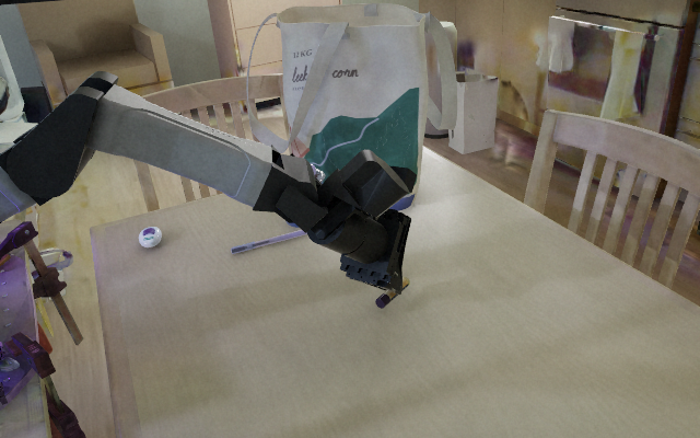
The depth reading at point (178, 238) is 107.2 centimetres.
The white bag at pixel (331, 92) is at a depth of 103.9 centimetres.
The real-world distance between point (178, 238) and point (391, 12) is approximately 58.5 centimetres.
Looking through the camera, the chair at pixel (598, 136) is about 114.8 centimetres away.
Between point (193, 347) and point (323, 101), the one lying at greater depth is point (323, 101).
